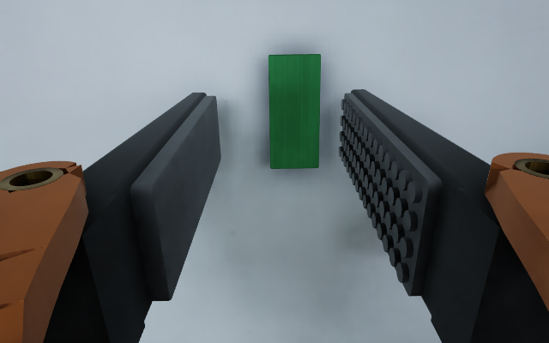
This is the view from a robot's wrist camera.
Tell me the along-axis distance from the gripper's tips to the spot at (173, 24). 3.8 cm
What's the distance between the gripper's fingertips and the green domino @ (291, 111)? 2.7 cm
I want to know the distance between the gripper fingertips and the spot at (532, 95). 10.6 cm
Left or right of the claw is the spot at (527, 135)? right
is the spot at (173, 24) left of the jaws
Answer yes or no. yes
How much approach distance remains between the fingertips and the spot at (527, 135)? 3.3 cm
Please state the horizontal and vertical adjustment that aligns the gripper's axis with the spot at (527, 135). right: 10.0 cm / down: 1.3 cm
